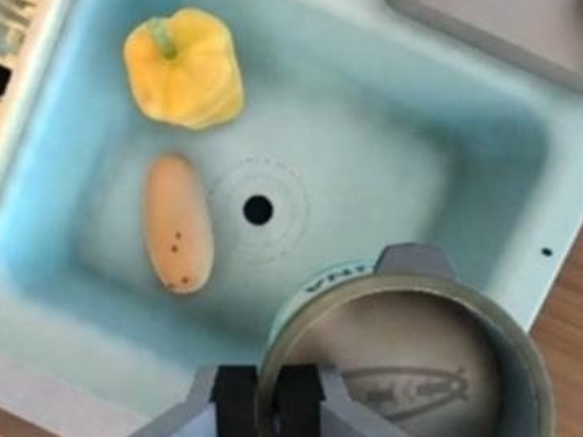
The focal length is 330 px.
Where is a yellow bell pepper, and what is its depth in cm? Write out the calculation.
Pixel: (186, 90)
Opposite edges: (170, 18), (197, 128)
Apparent size = sqrt((197 - 170)^2 + (128 - 18)^2) = 113 px
Real size: about 5.2 cm
Depth = focal length * real size / apparent size = 330 * 5.2 / 113 = 15.2 cm
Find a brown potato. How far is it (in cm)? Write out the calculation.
Pixel: (172, 247)
Opposite edges: (165, 153), (188, 291)
Apparent size = sqrt((188 - 165)^2 + (291 - 153)^2) = 140 px
Real size: about 7.4 cm
Depth = focal length * real size / apparent size = 330 * 7.4 / 140 = 17.4 cm
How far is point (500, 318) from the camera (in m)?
0.072
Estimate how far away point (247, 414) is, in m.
0.068
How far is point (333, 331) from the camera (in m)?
0.083
